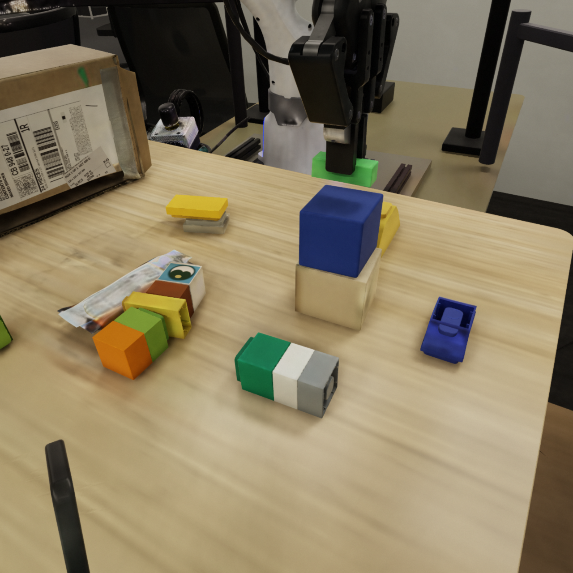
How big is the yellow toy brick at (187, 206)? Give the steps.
Physical size ≈ 6.6 cm
Opposite edges: (166, 205), (225, 209)
Apparent size = √((225 − 166)² + (209 − 205)²) = 59 px
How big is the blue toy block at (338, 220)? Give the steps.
Physical size ≈ 7.1 cm
Opposite edges: (331, 272), (344, 187)
Apparent size = √((344 − 331)² + (272 − 187)²) = 86 px
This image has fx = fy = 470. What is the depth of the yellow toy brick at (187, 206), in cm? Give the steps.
Depth = focal length × physical size / apparent size = 470 × 6.6 / 59 = 52.6 cm
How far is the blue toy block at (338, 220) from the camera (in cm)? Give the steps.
Depth = focal length × physical size / apparent size = 470 × 7.1 / 86 = 38.8 cm
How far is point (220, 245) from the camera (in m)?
0.52
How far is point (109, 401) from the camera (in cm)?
35.1
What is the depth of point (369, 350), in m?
0.39
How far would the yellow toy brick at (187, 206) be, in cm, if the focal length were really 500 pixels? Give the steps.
Depth = focal length × physical size / apparent size = 500 × 6.6 / 59 = 55.9 cm
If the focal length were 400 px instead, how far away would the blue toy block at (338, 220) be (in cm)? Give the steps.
Depth = focal length × physical size / apparent size = 400 × 7.1 / 86 = 33.0 cm
